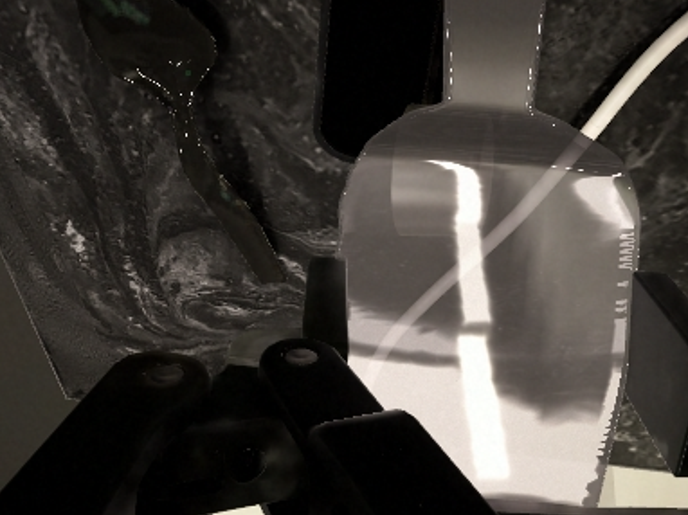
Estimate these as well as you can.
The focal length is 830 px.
### Give me the depth of the black spoon seen at (175, 54).
About 40.1 centimeters.

### I need the actual distance from the surface at (341, 470) to the black spoon seen at (175, 54), not the on-screen one.
Roughly 34.3 centimeters in a straight line.

### Distance of the surface at (197, 314) from the lens?
The surface at (197, 314) sits about 55.4 centimeters away.

### which is deeper the surface at (341, 470) or the surface at (153, 247)
It would be the surface at (153, 247).

### Compare the surface at (458, 474) with the surface at (685, 440): which one is closer to the camera?
The surface at (458, 474) is nearer.

### Tell me the distance from the viewpoint to the surface at (51, 505).
Roughly 8.6 centimeters.

### distance from camera to the surface at (420, 478)?
Looks like 8.8 centimeters.

